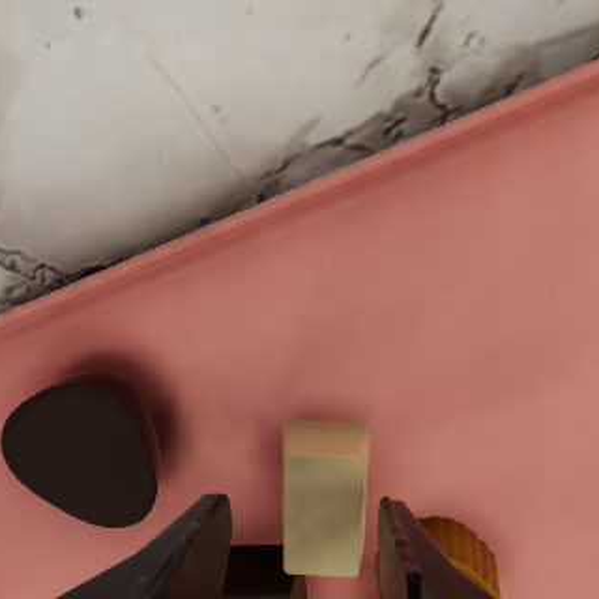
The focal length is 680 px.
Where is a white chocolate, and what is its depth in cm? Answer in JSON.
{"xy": [309, 450], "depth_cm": 15.2}
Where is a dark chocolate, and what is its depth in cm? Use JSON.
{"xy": [73, 452], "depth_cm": 15.2}
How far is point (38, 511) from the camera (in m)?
0.176
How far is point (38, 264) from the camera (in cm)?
15.6
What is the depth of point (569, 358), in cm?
15.3
